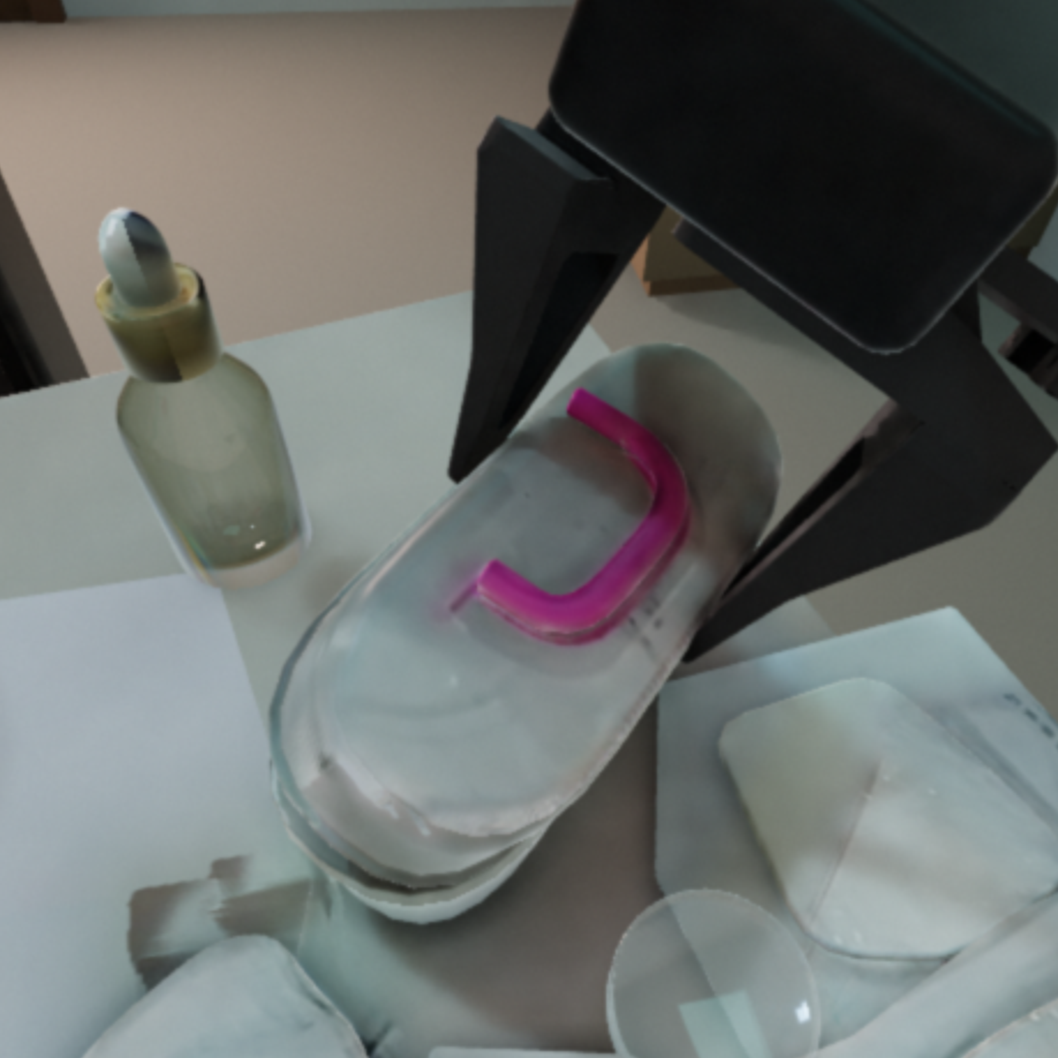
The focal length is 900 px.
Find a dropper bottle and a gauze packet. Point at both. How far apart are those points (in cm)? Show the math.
Dropper bottle: pixel (257, 522), depth ≈ 26.4 cm
Gauze packet: pixel (844, 777), depth ≈ 24.5 cm
Difference across the image ≈ 18.1 cm
Depth difference = 26.4 - 24.5 = 1.9 cm
Total distance = √(difference across the image² + depth difference²) = √(18.1² + 1.9²) = 18.2 cm
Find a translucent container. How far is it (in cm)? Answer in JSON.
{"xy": [367, 731], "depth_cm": 15.1}
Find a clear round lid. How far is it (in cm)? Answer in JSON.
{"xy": [690, 950], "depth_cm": 21.4}
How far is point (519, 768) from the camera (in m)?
0.160
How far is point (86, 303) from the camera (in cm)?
157.0
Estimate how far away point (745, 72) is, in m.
0.071
